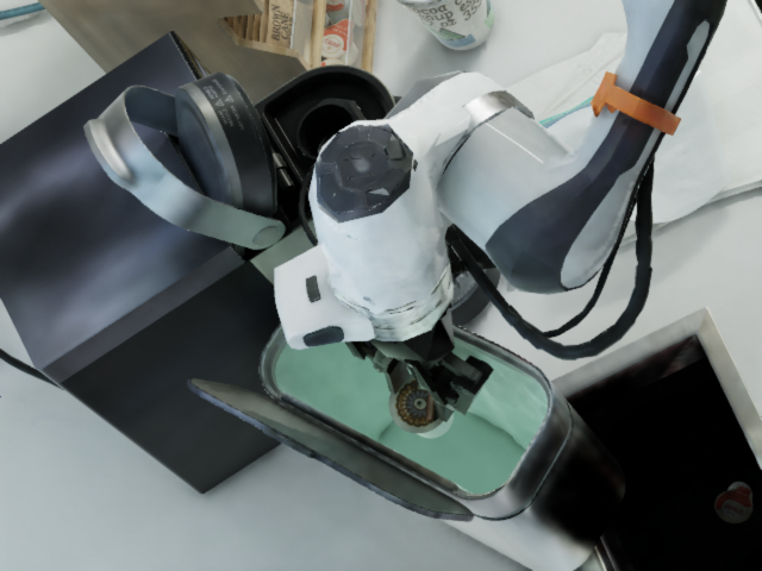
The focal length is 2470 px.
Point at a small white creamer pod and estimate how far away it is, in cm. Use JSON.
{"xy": [738, 512], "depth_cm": 231.1}
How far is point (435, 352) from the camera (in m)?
1.855
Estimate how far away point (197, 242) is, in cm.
190.0
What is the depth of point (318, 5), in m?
2.173
